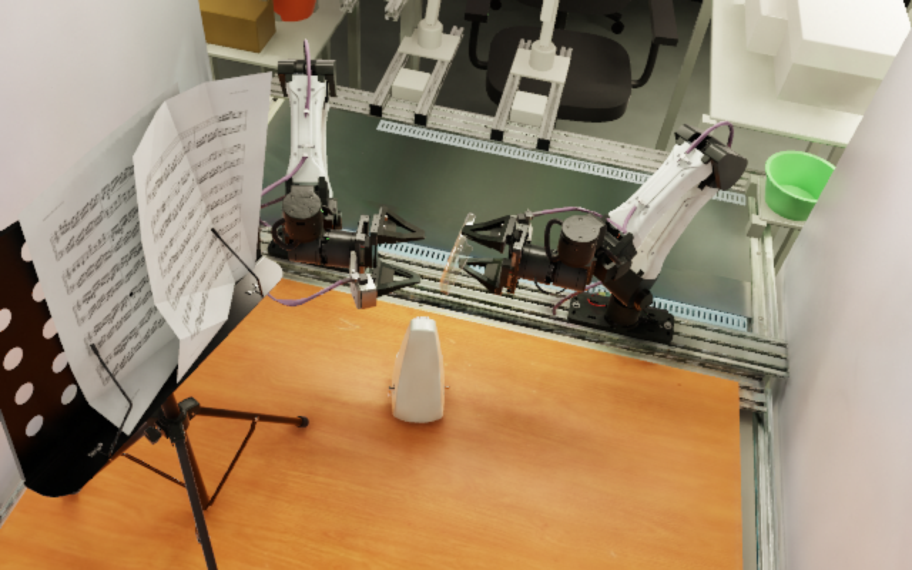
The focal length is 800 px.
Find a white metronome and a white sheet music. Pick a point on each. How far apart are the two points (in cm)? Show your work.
White metronome: pixel (408, 403), depth ≈ 132.7 cm
White sheet music: pixel (184, 270), depth ≈ 83.1 cm
Offset in the image plane ≈ 29.5 cm
Depth offset = 132.7 - 83.1 = 49.6 cm
Distance = √(offset in the image plane² + depth offset²) = √(29.5² + 49.6²) = 57.7 cm
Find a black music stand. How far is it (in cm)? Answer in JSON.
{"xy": [57, 443], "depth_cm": 76.3}
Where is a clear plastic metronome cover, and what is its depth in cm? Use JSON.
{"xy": [451, 267], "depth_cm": 122.2}
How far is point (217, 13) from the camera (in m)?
2.07
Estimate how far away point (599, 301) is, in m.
1.55
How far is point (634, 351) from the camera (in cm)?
151.8
